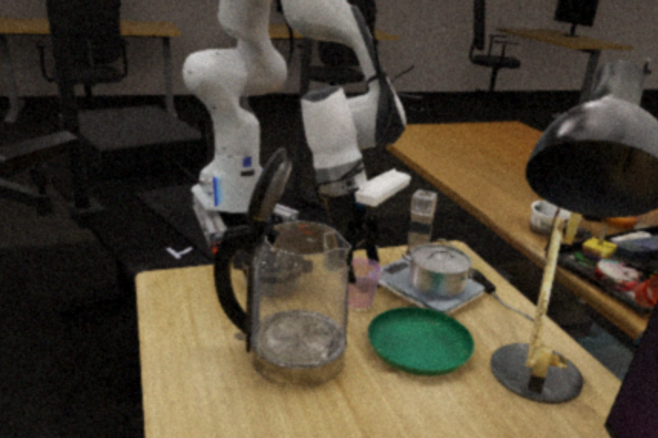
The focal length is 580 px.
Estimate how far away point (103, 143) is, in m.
1.79
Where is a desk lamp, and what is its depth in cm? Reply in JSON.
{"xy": [597, 155], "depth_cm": 70.7}
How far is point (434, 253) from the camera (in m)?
1.16
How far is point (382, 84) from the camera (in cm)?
105.2
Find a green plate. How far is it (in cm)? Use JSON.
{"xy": [405, 331], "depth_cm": 105.2}
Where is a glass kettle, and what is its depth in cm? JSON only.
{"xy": [295, 340], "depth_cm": 86.2}
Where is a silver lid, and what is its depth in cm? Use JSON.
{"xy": [428, 258], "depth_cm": 113.4}
